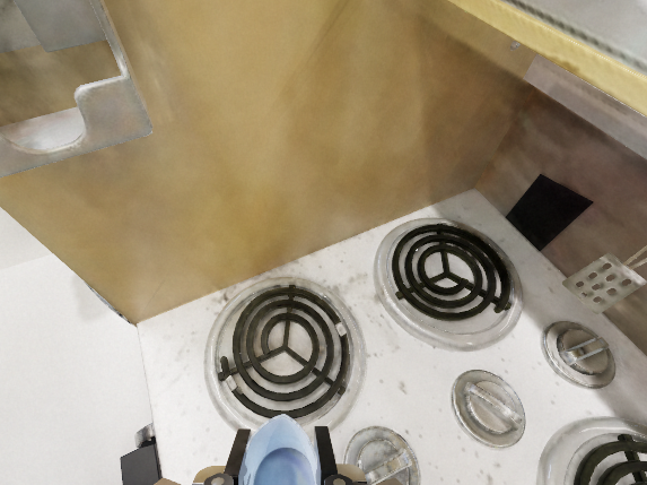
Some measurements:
### Report the distance the spot at pixel <303, 181> lies ahead of the fingertips along the gripper's heading.
The spot at pixel <303, 181>: 2.9 inches.

### In which direction and by how much should the end effector translate sideways to align with the hob knob located at <592, 353>?
Just about 9.5 inches right.

### fingers to the perforated utensil how far
Something like 9.4 inches.

### left/right distance from the fingertips to the spot at pixel <303, 181>
From here, 0.5 inches right.

### In the gripper's own coordinates, how far up or down is the hob knob located at <592, 353> from its approach axis?
Just 0.7 inches up.

